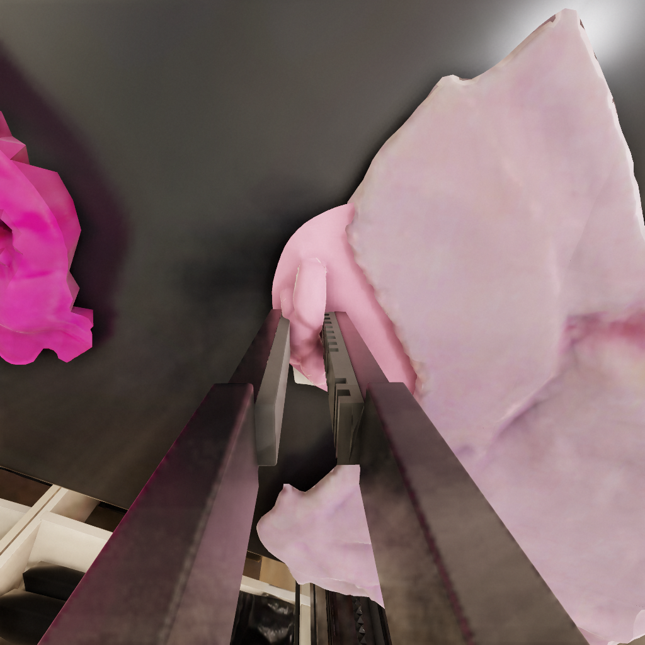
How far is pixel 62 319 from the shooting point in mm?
92

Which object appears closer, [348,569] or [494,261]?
[494,261]

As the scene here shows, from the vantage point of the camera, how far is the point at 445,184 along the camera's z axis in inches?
3.11

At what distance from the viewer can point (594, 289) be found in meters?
0.08

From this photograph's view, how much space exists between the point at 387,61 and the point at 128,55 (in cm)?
7.2

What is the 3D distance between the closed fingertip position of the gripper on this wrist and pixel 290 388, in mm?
31

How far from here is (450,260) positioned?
84 millimetres

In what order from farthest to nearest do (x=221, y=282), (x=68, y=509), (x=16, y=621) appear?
(x=68, y=509), (x=16, y=621), (x=221, y=282)

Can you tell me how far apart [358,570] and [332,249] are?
121 millimetres

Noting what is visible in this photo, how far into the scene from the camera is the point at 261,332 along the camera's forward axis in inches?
2.98

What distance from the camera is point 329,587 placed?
0.13m

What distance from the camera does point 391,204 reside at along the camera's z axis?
8.3 centimetres

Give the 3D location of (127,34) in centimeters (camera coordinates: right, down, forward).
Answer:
(-5.3, -7.8, 8.1)

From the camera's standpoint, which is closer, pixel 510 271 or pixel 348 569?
pixel 510 271

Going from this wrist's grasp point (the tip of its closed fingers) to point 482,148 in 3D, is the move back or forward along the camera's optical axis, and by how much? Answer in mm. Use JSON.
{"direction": "back", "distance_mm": 22}

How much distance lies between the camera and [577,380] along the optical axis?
8.9 centimetres

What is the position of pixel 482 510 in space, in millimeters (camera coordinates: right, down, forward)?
(13, 16, 25)

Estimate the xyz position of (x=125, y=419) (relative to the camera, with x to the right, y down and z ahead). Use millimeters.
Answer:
(-77, 38, 116)

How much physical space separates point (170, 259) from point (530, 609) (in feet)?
0.36

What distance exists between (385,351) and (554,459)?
61 millimetres

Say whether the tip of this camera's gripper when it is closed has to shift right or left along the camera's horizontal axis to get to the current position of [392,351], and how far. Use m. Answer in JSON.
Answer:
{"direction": "right", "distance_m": 0.028}

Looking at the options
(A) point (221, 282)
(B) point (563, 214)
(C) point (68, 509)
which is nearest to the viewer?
(B) point (563, 214)

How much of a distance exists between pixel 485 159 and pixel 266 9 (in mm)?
72

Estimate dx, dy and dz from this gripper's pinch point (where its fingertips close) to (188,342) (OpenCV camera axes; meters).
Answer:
(-0.044, 0.006, 0.009)

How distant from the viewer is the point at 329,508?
0.11 meters
